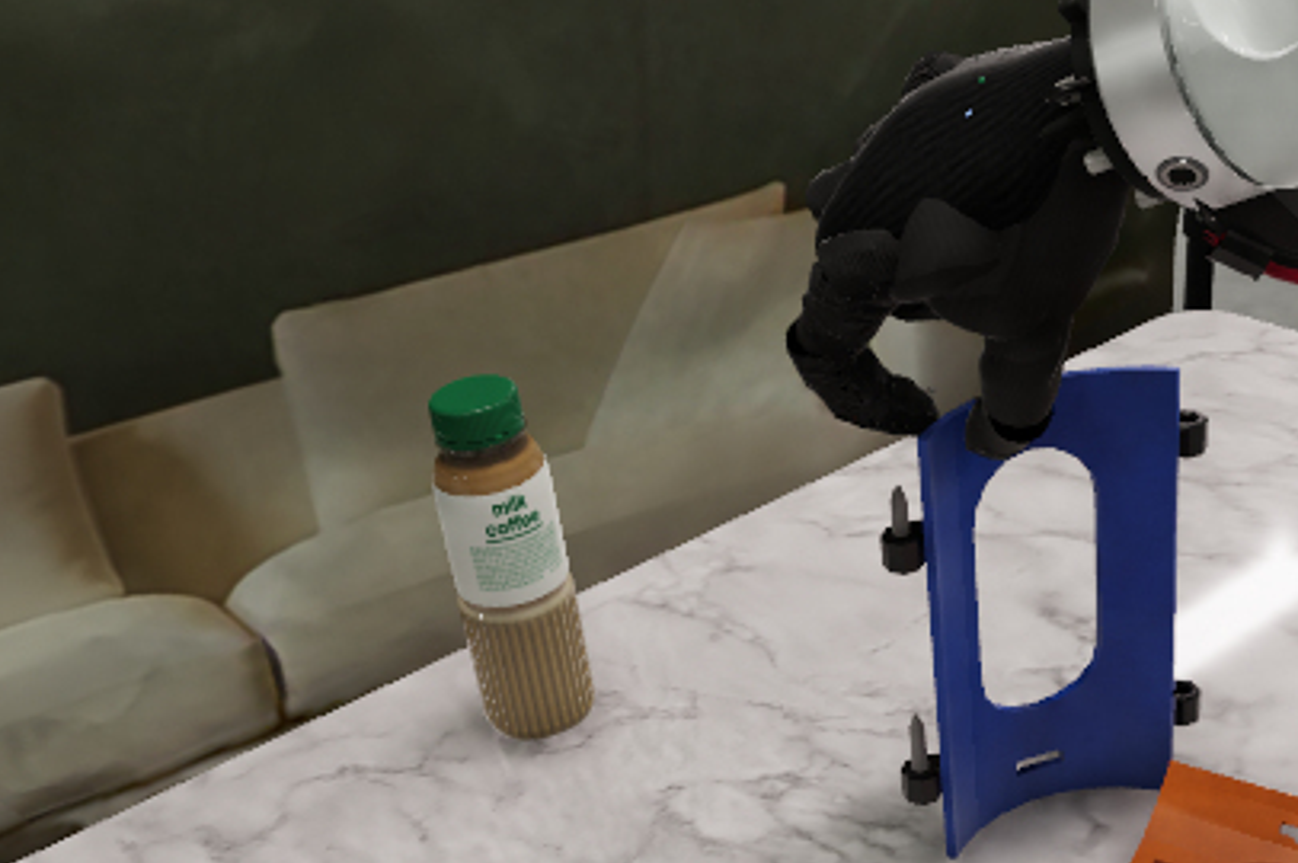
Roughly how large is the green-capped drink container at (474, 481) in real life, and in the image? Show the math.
Real size: about 17.3 cm
Edges: (468, 377), (547, 738)
Size in pixels = sqrt((547 - 468)^2 + (738 - 377)^2) = 370 px
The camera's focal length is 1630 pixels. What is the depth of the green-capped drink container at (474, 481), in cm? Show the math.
Distance = focal length * real size / size in pixels = 1630 * 17.3 / 370 = 76.2 cm
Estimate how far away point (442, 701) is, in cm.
80.6
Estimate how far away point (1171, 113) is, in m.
0.42
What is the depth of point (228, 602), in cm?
99.7
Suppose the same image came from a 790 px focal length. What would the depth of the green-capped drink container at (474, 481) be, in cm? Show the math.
Distance = focal length * real size / size in pixels = 790 * 17.3 / 370 = 36.9 cm
